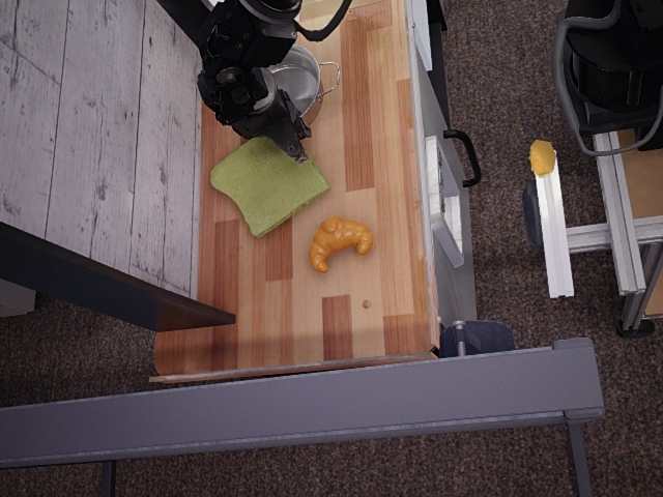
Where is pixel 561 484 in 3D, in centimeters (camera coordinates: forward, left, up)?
(103.2, -34.5, -35.3)

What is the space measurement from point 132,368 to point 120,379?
31 mm

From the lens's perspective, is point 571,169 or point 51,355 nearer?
point 571,169

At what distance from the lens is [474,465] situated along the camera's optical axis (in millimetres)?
1079

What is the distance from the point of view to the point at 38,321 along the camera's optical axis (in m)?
1.438

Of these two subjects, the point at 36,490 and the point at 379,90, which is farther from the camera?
the point at 36,490

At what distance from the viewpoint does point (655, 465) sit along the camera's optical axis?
1000 mm

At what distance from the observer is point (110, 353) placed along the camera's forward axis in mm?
1358

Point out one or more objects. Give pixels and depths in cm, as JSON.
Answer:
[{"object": "orange croissant", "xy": [336, 240], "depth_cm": 66.3}]

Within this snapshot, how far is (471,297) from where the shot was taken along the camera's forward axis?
42.48 inches

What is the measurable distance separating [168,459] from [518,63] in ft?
3.158

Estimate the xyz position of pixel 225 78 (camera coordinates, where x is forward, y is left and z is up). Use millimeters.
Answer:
(507, 78, 125)

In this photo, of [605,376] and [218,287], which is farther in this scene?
[605,376]

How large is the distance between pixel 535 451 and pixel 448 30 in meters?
0.787

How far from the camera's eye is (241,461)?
1.204 m

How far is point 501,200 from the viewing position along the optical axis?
3.917 ft

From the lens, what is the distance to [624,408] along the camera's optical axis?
1035 mm

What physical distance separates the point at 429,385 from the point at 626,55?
0.314m
